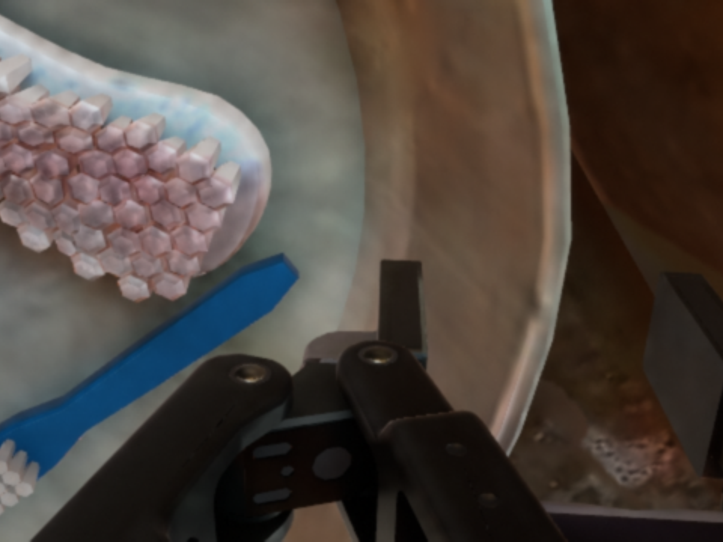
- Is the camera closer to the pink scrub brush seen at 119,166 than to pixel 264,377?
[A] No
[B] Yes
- [A] No
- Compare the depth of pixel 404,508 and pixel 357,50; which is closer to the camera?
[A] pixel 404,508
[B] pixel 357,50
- [A] pixel 404,508
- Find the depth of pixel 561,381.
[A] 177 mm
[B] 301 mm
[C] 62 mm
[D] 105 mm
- [B] 301 mm
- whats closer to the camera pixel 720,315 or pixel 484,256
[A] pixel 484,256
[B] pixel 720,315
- [B] pixel 720,315
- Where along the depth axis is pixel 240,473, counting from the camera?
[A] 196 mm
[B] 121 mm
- [B] 121 mm
